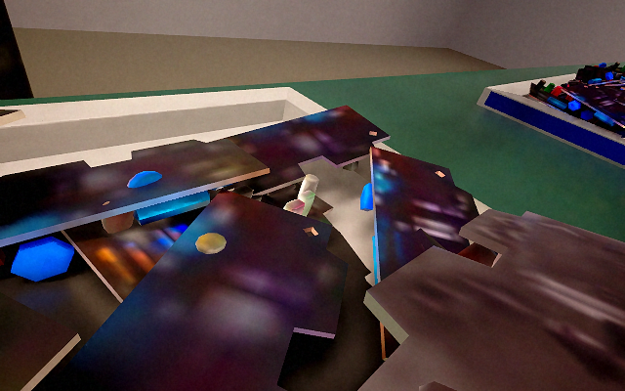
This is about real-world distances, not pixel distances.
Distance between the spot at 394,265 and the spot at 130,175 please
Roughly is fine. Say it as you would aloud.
Eight centimetres
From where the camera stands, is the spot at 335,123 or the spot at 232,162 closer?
The spot at 232,162
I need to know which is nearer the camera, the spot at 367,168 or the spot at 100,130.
The spot at 100,130
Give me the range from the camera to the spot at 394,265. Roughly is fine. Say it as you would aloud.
Nine centimetres
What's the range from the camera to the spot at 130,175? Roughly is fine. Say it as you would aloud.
Nine centimetres
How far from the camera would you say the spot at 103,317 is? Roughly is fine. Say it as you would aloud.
Seven centimetres
